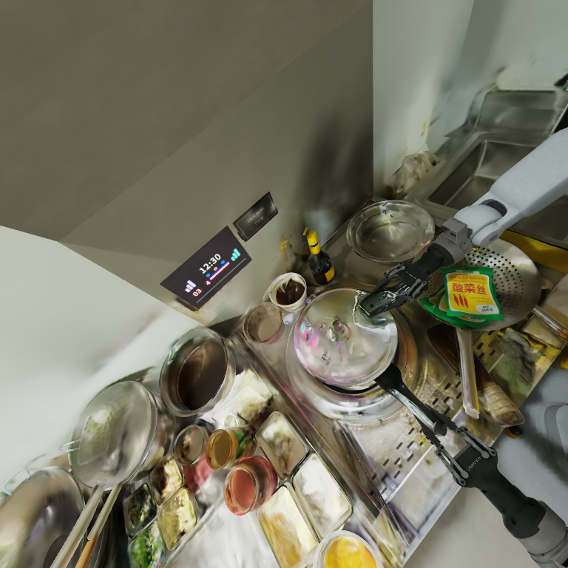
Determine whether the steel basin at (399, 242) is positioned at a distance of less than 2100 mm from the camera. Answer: Yes
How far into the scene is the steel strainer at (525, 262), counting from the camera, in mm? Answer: 632 mm
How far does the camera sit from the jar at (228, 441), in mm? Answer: 685 mm
